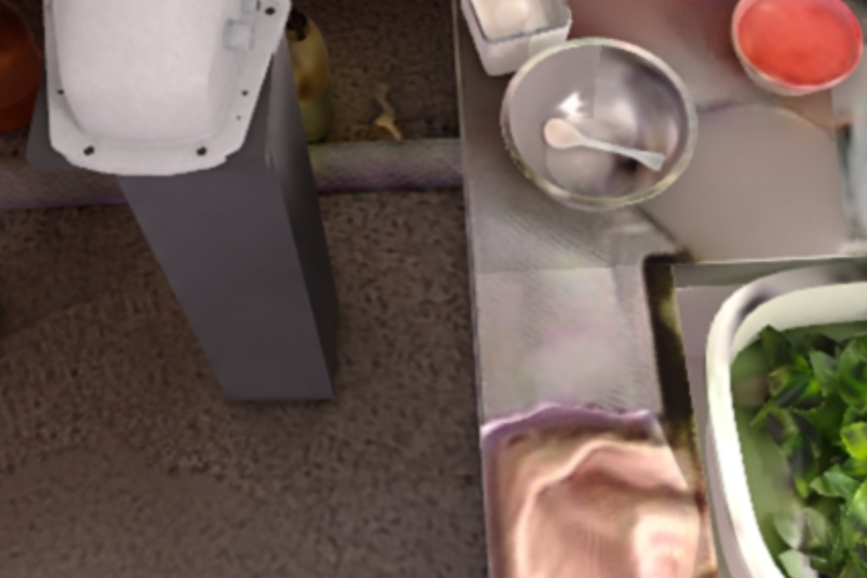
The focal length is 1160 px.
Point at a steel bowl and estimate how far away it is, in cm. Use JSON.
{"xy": [602, 84], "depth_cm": 82.2}
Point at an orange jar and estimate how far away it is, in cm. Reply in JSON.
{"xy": [13, 78], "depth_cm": 148.1}
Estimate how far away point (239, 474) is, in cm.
150.5
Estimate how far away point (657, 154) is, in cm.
78.8
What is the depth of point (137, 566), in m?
1.445
